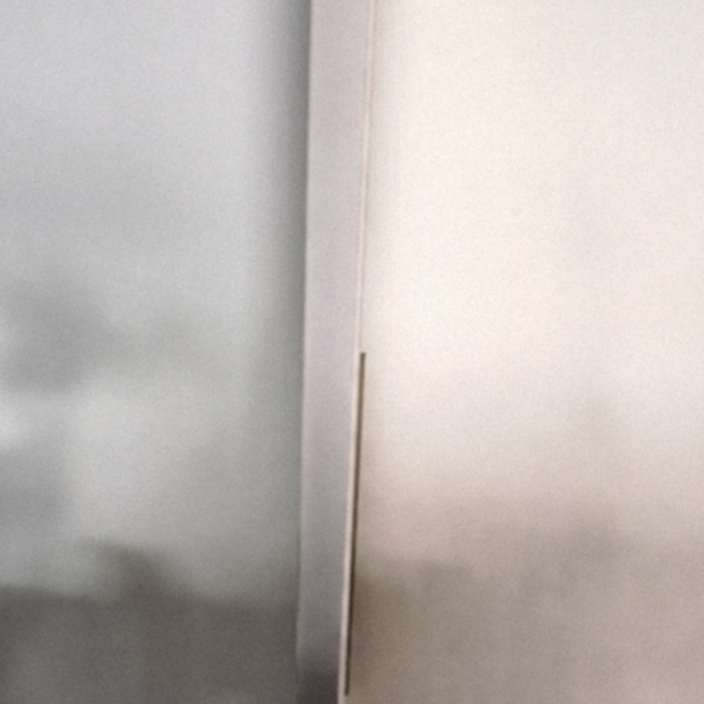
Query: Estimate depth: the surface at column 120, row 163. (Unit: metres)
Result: 0.117 m
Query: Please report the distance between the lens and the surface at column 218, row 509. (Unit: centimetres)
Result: 13.9 cm
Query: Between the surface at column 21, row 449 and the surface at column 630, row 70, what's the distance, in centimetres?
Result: 10.2 cm
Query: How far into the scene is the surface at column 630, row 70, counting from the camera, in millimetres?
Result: 111 mm
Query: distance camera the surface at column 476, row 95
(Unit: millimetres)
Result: 112 mm
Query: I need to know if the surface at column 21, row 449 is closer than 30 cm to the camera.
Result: Yes
